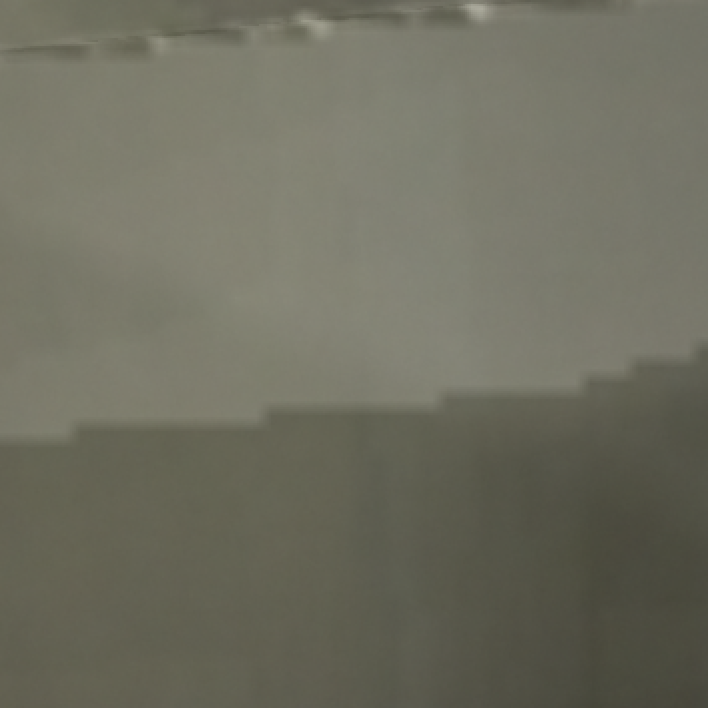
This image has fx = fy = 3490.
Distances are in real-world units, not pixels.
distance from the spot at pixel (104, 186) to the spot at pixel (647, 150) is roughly 49 millimeters
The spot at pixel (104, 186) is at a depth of 312 millimeters.
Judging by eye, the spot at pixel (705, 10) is 309 millimeters from the camera.
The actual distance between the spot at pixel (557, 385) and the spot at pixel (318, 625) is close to 35 millimeters.
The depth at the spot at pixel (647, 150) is 317 millimeters.
